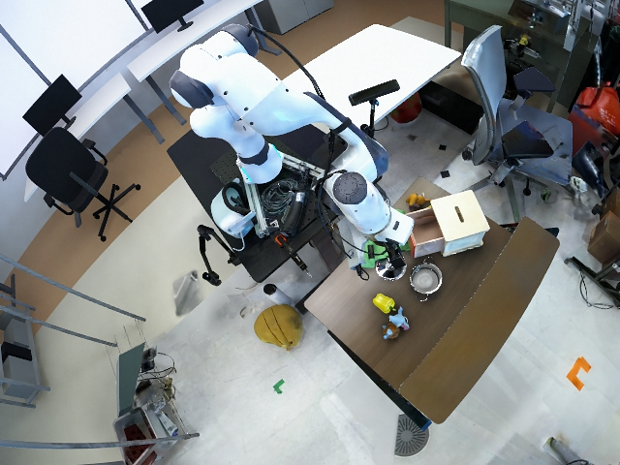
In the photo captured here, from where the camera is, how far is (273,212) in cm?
111.9

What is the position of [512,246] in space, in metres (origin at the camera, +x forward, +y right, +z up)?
(0.750, 0.577, -0.040)

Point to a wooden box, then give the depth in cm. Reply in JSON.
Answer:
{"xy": [455, 233], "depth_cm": 83.4}

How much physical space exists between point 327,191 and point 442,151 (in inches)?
63.04

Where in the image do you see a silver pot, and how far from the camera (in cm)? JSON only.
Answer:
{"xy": [422, 281], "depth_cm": 90.8}

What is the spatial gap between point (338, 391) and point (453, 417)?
609 millimetres

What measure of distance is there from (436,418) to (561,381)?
1.166 meters

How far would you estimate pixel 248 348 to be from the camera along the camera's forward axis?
1.672 meters

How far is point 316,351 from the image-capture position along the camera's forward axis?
5.154 ft

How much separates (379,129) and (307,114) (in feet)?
5.724

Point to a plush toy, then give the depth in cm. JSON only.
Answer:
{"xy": [389, 333], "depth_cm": 82.2}

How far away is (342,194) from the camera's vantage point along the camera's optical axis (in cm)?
58.7

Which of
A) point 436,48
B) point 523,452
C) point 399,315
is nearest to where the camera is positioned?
point 399,315

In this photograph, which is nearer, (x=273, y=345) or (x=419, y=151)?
(x=273, y=345)

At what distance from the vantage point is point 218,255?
2020 mm

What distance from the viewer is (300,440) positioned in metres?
1.361

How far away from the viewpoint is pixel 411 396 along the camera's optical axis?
25.85 inches

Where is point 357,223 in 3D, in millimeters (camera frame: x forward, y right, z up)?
(630, 98, 19)

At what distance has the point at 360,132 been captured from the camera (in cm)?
62.9

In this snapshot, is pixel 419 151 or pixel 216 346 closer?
pixel 216 346
